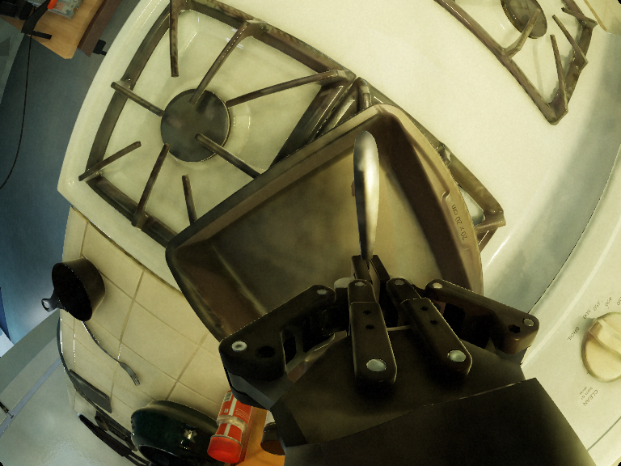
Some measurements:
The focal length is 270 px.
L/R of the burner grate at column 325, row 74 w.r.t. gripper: Left
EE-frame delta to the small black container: Left by 13in, down by 2in, forward by 2in
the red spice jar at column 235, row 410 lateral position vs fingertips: Left by 5in
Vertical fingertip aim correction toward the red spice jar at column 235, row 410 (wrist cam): Down
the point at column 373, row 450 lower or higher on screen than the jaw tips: Lower
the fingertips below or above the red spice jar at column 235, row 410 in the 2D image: Above
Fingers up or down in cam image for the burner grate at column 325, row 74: Up
